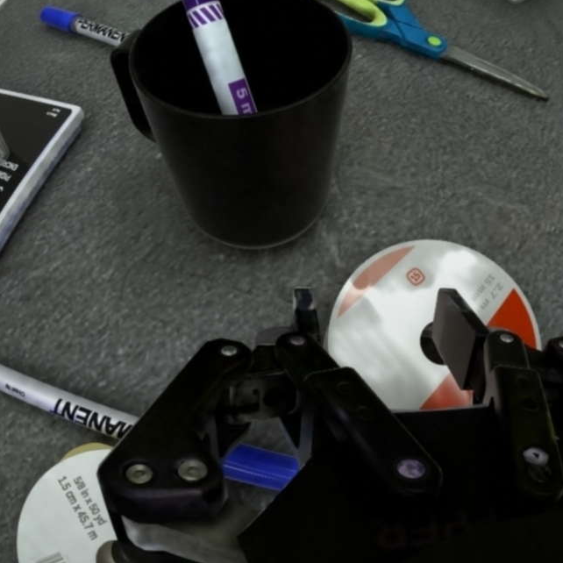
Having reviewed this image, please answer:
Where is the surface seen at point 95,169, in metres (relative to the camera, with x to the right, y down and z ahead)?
(-0.114, -0.067, 0.258)

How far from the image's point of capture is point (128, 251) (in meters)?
0.236

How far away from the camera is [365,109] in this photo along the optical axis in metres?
0.271

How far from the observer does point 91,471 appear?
0.171m

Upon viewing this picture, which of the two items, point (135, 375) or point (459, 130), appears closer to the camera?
point (135, 375)

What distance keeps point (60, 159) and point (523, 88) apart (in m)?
0.320

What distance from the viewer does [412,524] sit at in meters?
0.068

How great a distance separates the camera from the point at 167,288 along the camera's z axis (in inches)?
8.90

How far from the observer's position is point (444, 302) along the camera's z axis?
16.3cm

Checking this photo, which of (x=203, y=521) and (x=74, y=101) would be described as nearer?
(x=203, y=521)

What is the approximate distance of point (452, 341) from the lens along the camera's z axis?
153 millimetres

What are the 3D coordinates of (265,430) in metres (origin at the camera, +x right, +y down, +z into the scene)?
(-0.007, 0.067, 0.200)

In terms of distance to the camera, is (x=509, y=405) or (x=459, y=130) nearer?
(x=509, y=405)

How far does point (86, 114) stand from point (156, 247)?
121 mm

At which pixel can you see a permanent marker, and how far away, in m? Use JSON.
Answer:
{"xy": [5, 383], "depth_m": 0.193}

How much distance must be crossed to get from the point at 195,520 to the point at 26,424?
0.169m

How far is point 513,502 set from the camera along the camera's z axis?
0.226ft

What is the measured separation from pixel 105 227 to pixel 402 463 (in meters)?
0.215
